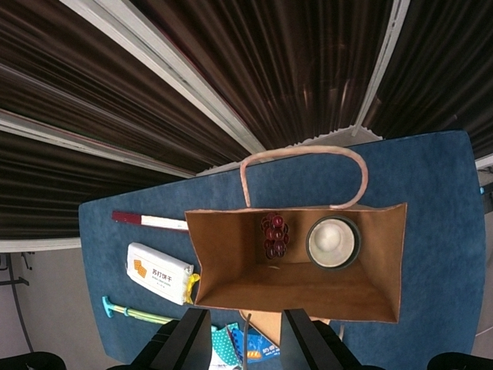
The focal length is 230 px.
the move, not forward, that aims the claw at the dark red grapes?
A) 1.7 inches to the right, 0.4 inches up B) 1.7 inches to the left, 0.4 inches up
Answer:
A)
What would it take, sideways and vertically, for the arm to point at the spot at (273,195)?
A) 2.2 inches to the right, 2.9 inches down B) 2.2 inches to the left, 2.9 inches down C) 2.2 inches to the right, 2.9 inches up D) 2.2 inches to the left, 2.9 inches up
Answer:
C)
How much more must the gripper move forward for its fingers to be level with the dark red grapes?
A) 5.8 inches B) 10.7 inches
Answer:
B)
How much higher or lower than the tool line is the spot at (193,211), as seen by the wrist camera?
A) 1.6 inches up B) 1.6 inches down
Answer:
A)
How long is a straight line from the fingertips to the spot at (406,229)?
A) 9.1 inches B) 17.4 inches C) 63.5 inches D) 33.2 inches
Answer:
B)
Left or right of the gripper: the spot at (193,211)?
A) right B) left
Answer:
B)
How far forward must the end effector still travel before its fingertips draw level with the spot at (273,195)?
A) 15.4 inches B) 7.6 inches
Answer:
A)
